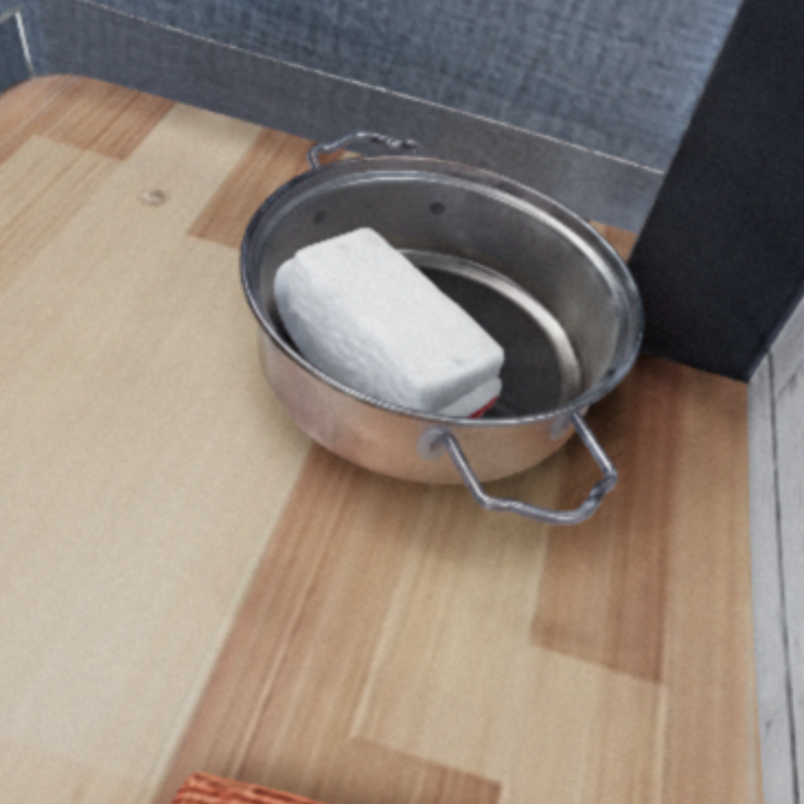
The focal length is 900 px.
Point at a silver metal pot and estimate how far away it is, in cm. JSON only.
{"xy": [550, 380], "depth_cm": 24.3}
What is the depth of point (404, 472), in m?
0.207
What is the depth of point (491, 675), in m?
0.184
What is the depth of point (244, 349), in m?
0.235
